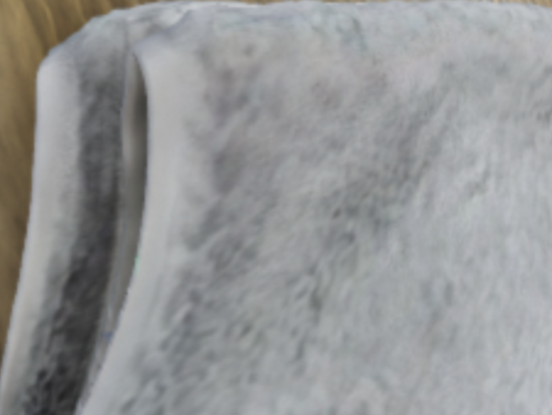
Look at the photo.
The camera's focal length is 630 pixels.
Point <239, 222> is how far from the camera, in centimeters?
Estimated at 8.1 centimeters.
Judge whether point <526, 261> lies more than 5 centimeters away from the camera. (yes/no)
yes
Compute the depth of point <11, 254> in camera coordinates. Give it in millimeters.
Somewhere near 92 millimeters.
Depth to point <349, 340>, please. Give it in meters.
Somewhere near 0.096 meters.
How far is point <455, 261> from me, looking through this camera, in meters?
0.104 meters or so.
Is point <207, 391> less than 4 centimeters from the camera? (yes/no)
no
